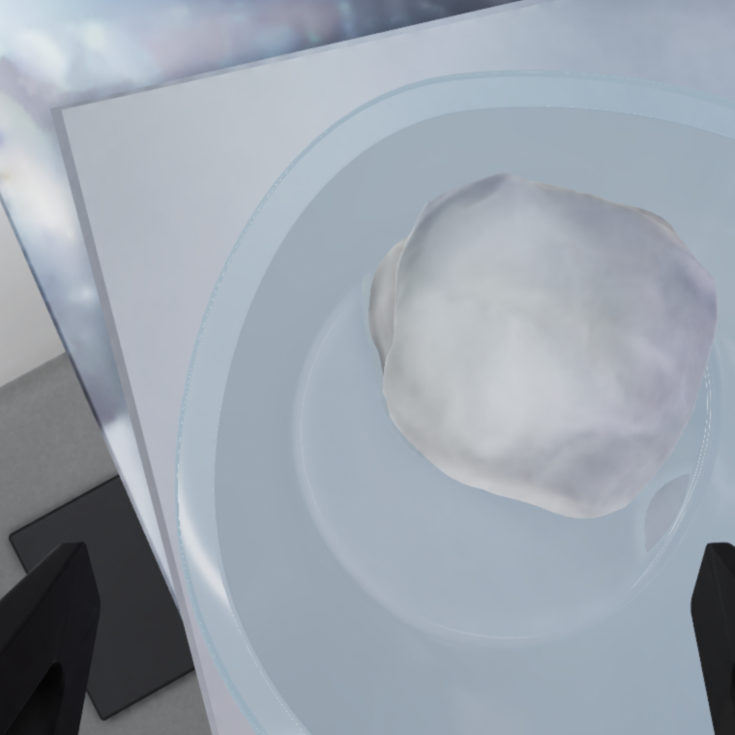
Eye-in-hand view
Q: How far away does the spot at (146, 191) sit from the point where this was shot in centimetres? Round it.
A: 32
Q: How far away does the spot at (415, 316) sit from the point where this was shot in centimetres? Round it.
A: 24
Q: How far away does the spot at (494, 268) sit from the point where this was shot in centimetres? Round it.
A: 22
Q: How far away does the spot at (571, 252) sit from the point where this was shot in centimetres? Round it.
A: 22
